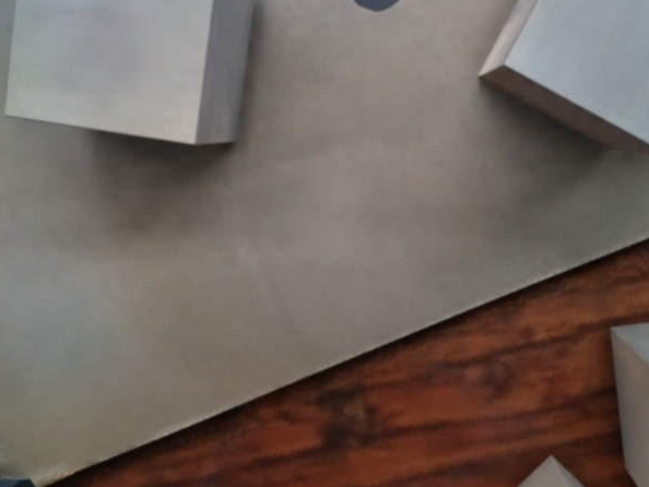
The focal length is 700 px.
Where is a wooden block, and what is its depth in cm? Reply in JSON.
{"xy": [146, 43], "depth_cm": 21.5}
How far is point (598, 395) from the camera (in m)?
0.290
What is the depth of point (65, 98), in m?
0.217
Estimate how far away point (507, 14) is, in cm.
26.9
